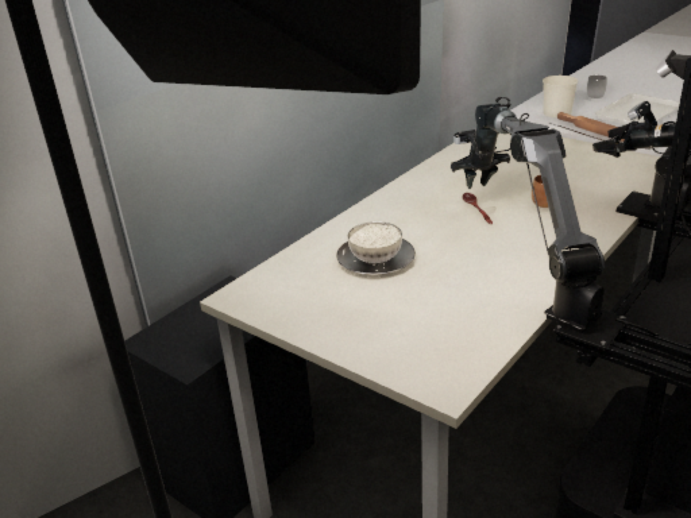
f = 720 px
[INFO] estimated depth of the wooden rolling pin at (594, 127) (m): 2.38
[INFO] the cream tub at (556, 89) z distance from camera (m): 2.49
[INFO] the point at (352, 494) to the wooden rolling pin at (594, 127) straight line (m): 1.41
